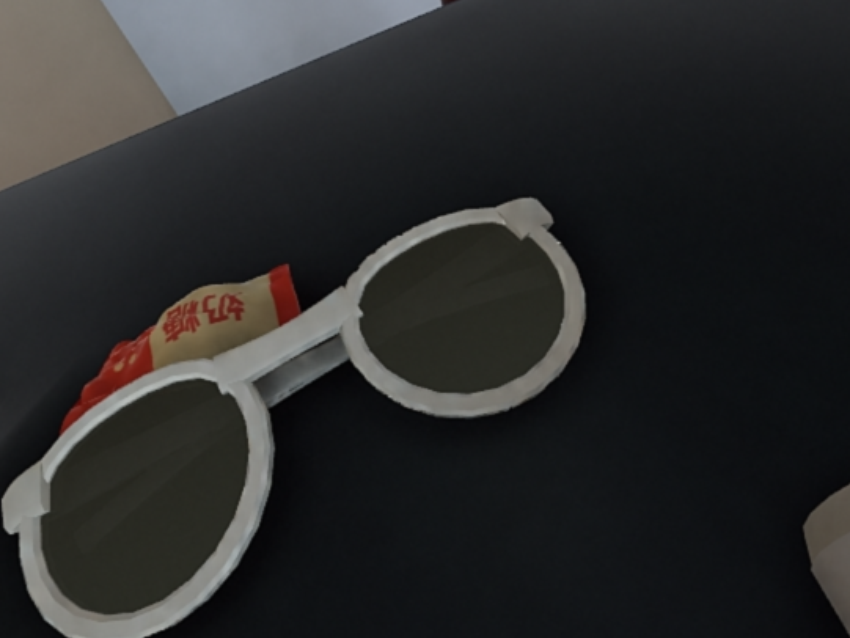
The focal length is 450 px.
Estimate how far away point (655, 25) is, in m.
0.17
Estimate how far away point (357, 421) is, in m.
0.09
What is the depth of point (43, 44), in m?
1.33
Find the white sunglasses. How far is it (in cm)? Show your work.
Pixel: (445, 324)
Endpoints: (26, 582), (561, 245)
Size in the image = sqrt((561 - 26)^2 + (582 - 245)^2) = 632 px
True size: about 11.2 cm
Distance from the camera = focal length * true size / size in the image = 450 * 11.2 / 632 = 8.0 cm
